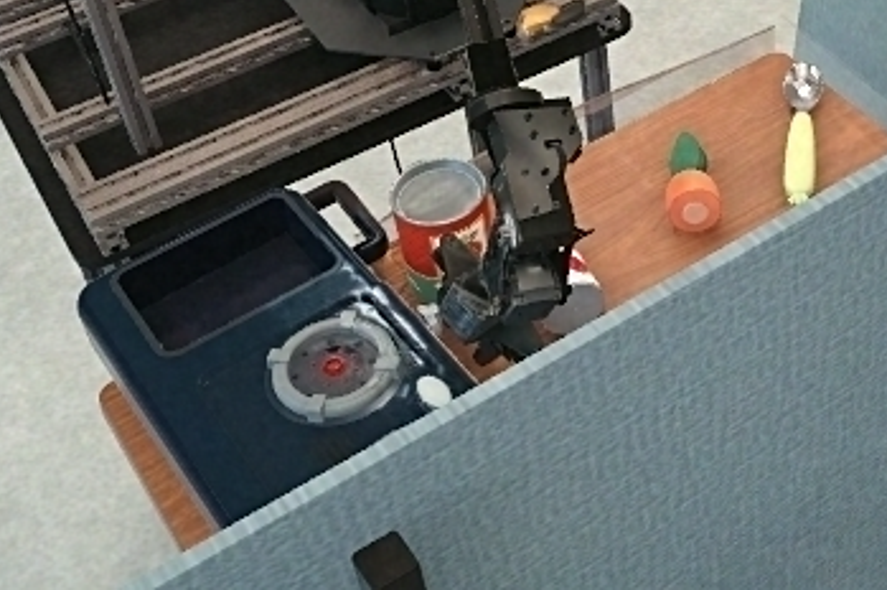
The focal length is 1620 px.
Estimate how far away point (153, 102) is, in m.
1.307
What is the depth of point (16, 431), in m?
1.987
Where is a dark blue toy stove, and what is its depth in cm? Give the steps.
Pixel: (242, 298)
Edge pixels: (137, 416), (379, 279)
Apparent size = sqrt((379 - 137)^2 + (416 - 279)^2) = 278 px
Actual size: about 17.8 cm
Depth = focal length * actual size / apparent size = 1620 * 17.8 / 278 = 103.7 cm
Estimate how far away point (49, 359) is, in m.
2.073
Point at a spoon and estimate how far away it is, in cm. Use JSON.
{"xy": [801, 85], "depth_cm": 125.9}
